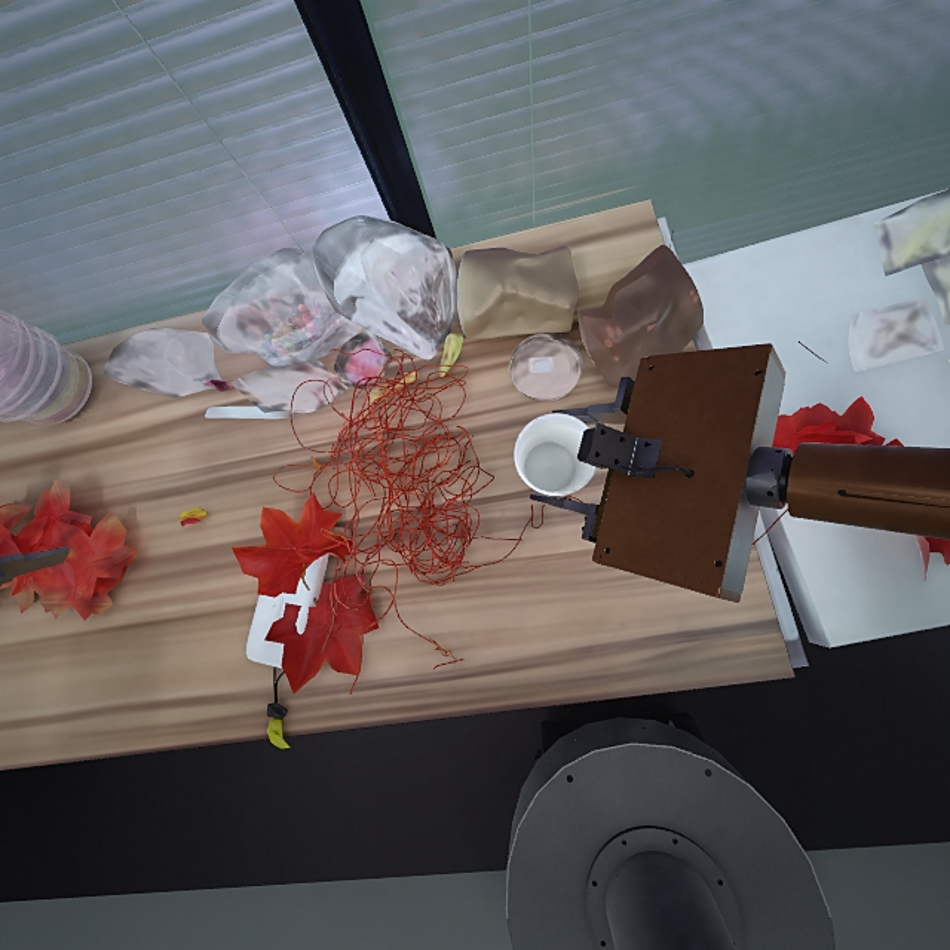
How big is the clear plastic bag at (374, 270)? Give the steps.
True size ≈ 18.9 cm
Edge pixels: (316, 240), (454, 311)
Size in pixels = √((454 − 316)² + (311 − 240)²) = 155 px
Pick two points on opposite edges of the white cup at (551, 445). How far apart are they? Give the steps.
True size ≈ 7.2 cm
Edge pixels: (545, 414), (561, 495)
Size in pixels = √((561 − 545)² + (495 − 414)²) = 83 px
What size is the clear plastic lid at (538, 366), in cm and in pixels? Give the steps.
True size ≈ 9.3 cm
Edge pixels: (509, 366), (583, 366)
Size in pixels = 583 − 509 = 74 px
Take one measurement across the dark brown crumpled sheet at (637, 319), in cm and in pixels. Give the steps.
True size ≈ 13.9 cm
Edge pixels: (587, 352), (694, 283)
Size in pixels = √((694 − 587)² + (352 − 283)²) = 127 px
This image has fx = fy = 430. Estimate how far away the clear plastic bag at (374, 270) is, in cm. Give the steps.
Depth = focal length × true size ÷ size in pixels = 430 × 18.9 ÷ 155 = 52.4 cm
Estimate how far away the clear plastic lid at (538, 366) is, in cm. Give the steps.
Depth = focal length × true size ÷ size in pixels = 430 × 9.3 ÷ 74 = 54.0 cm
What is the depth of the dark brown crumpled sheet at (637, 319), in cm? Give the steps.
Depth = focal length × true size ÷ size in pixels = 430 × 13.9 ÷ 127 = 47.1 cm
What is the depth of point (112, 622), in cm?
55.9
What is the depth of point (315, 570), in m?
0.506
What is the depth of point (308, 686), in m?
0.503
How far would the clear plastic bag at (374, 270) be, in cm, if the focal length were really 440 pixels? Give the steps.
Depth = focal length × true size ÷ size in pixels = 440 × 18.9 ÷ 155 = 53.7 cm
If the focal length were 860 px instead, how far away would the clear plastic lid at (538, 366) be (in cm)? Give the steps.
Depth = focal length × true size ÷ size in pixels = 860 × 9.3 ÷ 74 = 108.1 cm
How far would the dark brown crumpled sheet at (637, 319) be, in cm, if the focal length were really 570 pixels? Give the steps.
Depth = focal length × true size ÷ size in pixels = 570 × 13.9 ÷ 127 = 62.4 cm
